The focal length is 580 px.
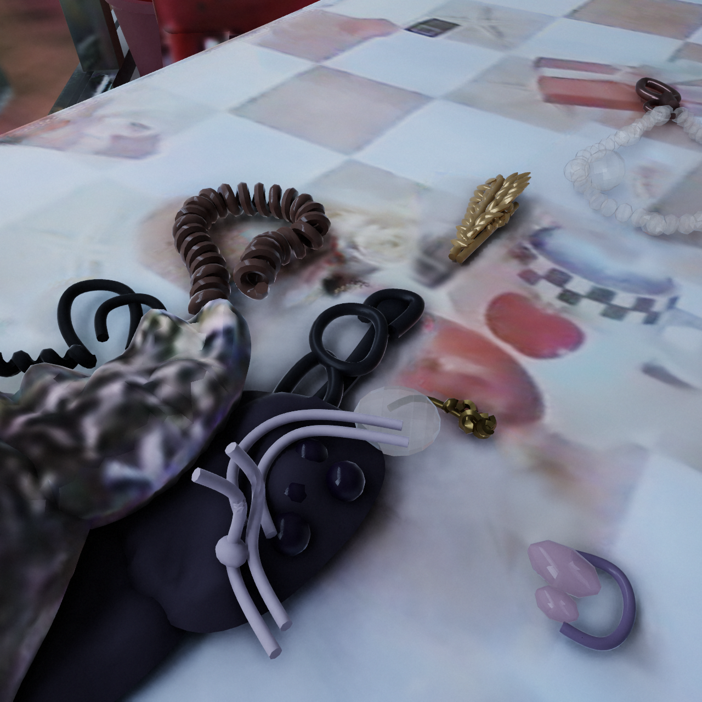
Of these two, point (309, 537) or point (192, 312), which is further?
point (192, 312)

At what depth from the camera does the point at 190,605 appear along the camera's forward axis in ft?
0.313

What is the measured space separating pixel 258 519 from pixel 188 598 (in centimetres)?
1.7

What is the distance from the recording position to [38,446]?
0.101 meters

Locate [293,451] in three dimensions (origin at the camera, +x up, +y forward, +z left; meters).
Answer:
(-0.020, 0.113, 0.011)

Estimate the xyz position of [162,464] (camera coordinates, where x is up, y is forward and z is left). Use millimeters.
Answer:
(-21, 106, 35)

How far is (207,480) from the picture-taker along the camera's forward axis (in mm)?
85

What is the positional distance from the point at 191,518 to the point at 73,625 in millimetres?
25

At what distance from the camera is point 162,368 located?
0.113 meters

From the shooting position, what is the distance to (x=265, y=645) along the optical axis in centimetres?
8.7

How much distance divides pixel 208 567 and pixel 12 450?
0.039m

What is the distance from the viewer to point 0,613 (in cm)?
8.4

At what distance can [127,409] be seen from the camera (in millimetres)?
106

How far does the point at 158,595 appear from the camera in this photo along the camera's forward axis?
0.100 m

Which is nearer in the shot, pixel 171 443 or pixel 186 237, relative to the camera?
pixel 171 443

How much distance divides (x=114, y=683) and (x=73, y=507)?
0.095 ft
